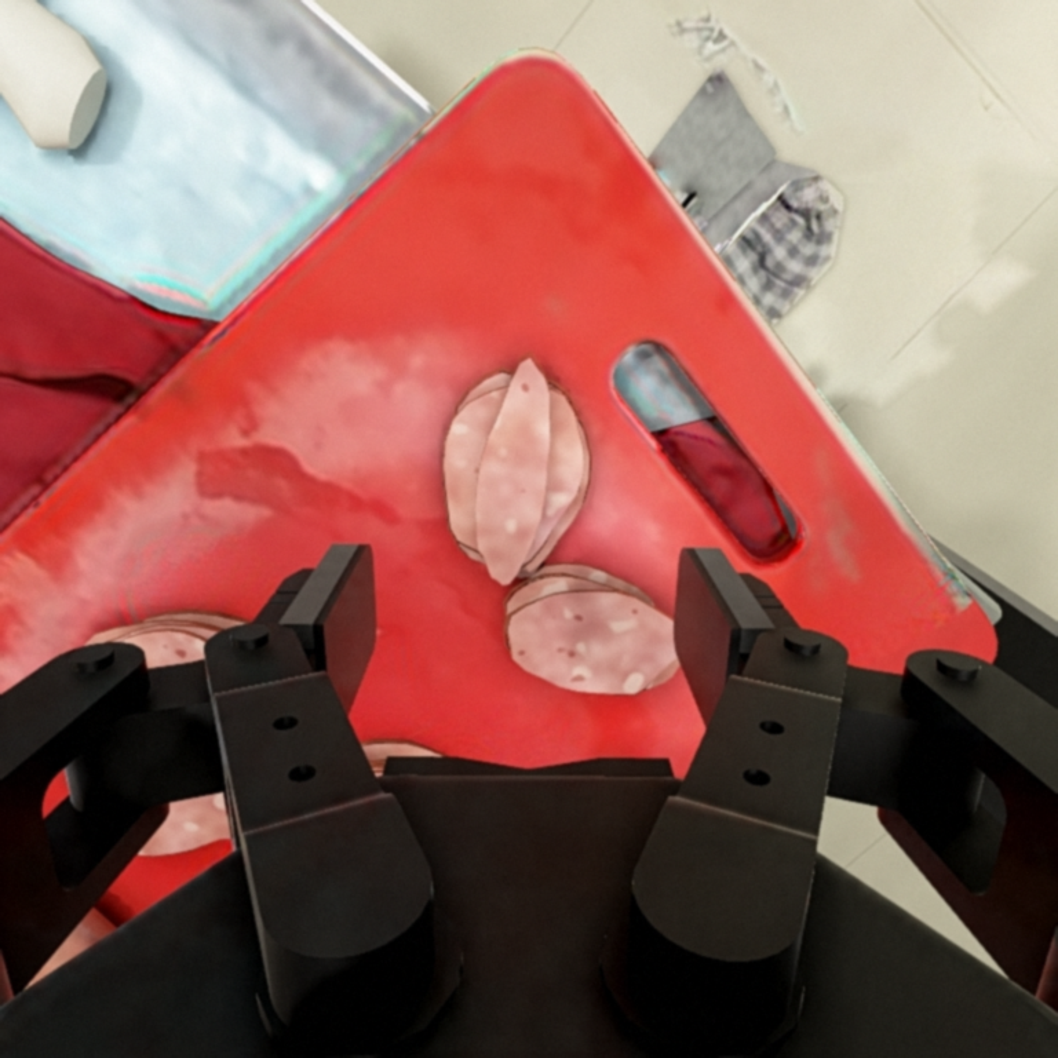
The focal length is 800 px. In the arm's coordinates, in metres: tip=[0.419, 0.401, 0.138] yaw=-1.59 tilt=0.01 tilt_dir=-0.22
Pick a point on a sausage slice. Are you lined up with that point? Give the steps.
Sausage slice: pixel (561, 528)
Going straight down, the gripper lands at: (523, 468)
Offset right in the picture: about 0.012 m
Offset up in the picture: about -0.022 m
Picture right, in the arm's axes = (cos(yaw), sin(yaw)) = (cos(-1.59), sin(-1.59)) = (-0.019, -1.000)
Picture up, in the arm's axes = (-sin(yaw), cos(yaw)) = (1.000, -0.019)
Move = offset right * picture right + offset up * picture up = 0.012 * (-0.019, -1.000) + (-0.022) * (1.000, -0.019) = (-0.022, -0.012) m
Target = tip + move = (0.419, 0.401) + (-0.022, -0.012) = (0.397, 0.389) m
Length of the move = sqrt((-0.022)^2 + (-0.012)^2) = 0.025 m
Lined up (within 0.02 m)? 0.025 >= 0.02, so no
